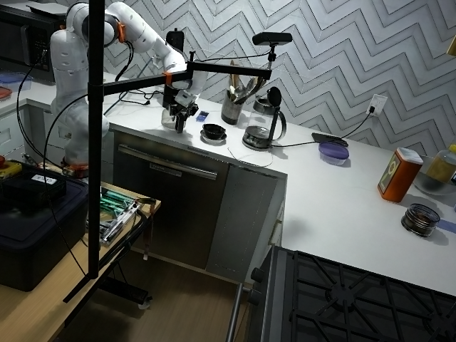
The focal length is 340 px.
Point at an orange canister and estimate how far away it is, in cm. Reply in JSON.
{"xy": [397, 184], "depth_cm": 149.8}
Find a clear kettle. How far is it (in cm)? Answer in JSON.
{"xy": [264, 125], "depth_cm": 164.9}
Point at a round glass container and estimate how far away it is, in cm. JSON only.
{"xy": [420, 229], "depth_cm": 134.6}
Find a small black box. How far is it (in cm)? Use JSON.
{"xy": [31, 194], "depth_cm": 103.2}
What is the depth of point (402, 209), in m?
1.511
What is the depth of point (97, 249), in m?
1.051
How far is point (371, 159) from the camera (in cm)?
190.5
